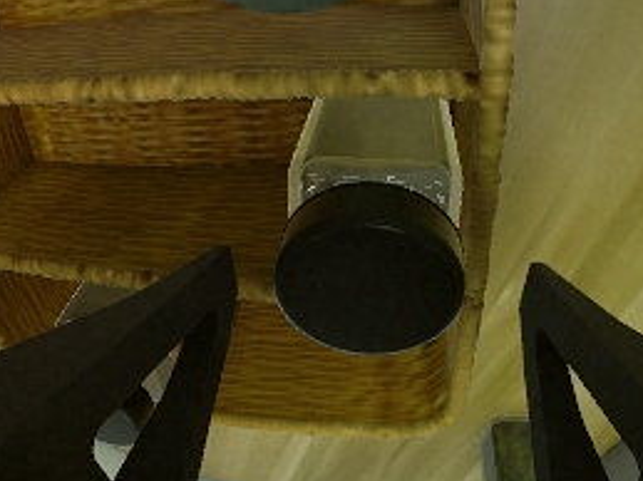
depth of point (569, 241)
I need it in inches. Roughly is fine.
9

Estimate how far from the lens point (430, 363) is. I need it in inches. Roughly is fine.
9

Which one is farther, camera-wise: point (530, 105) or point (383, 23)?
point (530, 105)

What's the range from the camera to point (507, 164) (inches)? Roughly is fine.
8

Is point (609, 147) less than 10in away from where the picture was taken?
yes

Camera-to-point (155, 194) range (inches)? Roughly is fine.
8

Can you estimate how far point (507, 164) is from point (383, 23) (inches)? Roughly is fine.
4

